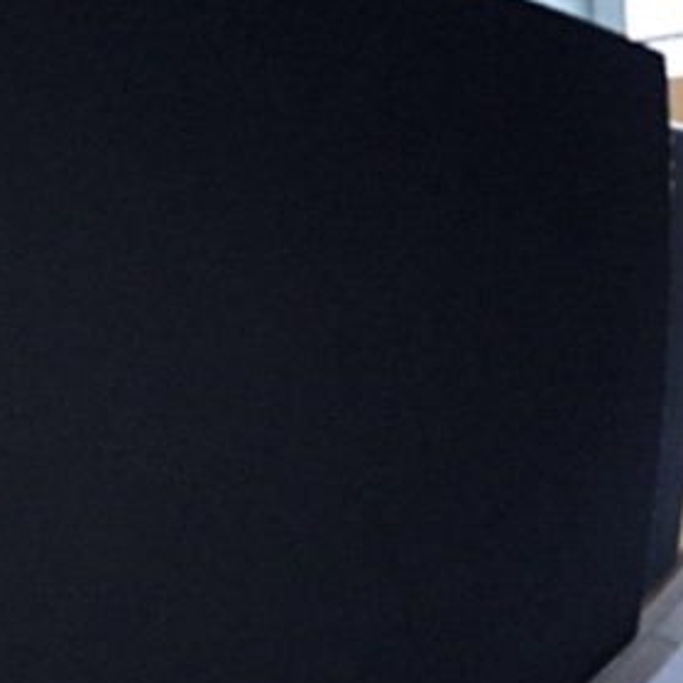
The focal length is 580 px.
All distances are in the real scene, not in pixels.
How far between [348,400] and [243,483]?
0.112 ft

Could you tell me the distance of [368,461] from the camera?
0.155 meters

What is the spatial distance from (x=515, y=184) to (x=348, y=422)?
8.7cm

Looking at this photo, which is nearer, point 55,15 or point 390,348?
point 55,15

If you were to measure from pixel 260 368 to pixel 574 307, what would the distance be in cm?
11.8

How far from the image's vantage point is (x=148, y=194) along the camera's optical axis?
111 millimetres

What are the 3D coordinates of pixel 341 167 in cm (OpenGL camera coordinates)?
(-0.1, 4.1, -13.3)

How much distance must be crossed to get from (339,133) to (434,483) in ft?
0.339

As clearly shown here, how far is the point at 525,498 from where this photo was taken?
0.196m

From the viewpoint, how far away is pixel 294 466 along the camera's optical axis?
0.143 m

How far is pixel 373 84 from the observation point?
13.3 cm

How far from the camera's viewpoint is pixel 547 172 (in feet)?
0.567

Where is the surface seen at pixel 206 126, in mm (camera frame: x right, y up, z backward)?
(-30, 43, -114)

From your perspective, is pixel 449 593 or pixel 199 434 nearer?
pixel 199 434

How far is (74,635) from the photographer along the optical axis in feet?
0.387

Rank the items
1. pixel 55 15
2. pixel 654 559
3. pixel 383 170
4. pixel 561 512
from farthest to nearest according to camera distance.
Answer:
1. pixel 654 559
2. pixel 561 512
3. pixel 383 170
4. pixel 55 15

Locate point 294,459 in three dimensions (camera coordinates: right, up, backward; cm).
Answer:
(-1.2, -2.9, -14.2)

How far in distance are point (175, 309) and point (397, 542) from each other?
0.308 feet

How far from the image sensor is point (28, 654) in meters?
0.112

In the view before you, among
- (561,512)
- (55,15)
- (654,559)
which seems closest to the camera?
(55,15)

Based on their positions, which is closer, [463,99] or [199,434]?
[199,434]

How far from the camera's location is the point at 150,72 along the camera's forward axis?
10.5 cm

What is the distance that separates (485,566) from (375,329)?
10.2 centimetres
